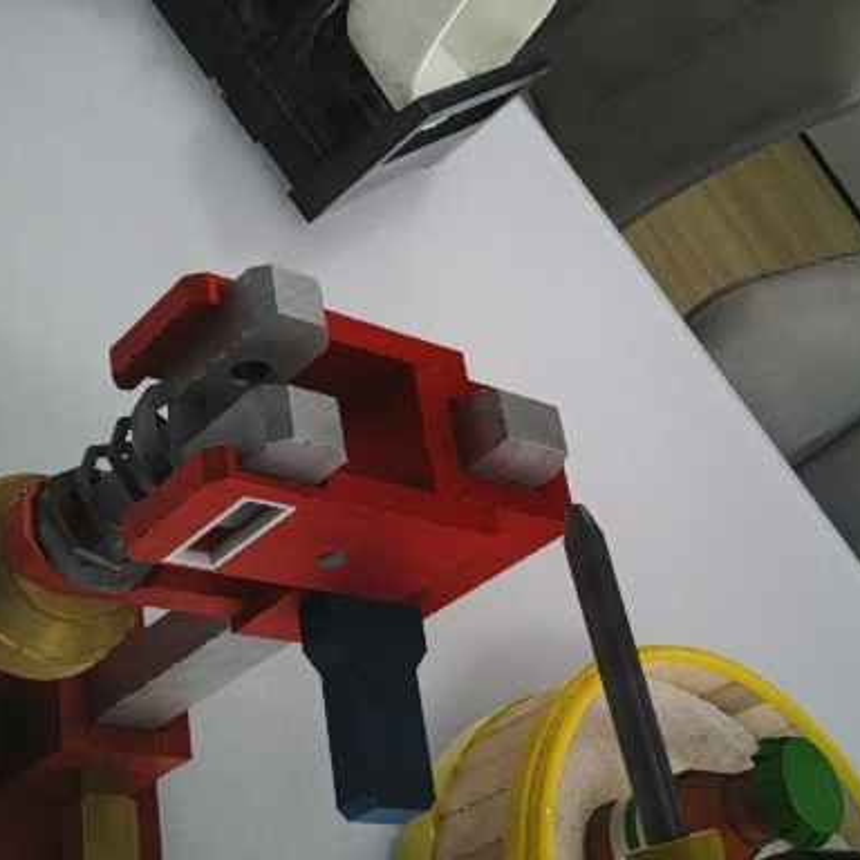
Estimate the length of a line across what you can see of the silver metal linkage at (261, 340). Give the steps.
True size: about 3.7 cm
Edge pixels: (249, 472), (269, 264)
Size in the image = sqrt((269 - 249)^2 + (472 - 264)^2) = 209 px
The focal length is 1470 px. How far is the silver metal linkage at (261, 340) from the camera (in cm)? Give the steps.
Distance from the camera = focal length * true size / size in the image = 1470 * 3.7 / 209 = 26.0 cm
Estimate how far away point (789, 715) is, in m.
0.55
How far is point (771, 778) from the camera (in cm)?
44.2
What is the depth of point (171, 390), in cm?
26.7
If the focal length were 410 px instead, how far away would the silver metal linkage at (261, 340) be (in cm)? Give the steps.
Distance from the camera = focal length * true size / size in the image = 410 * 3.7 / 209 = 7.3 cm
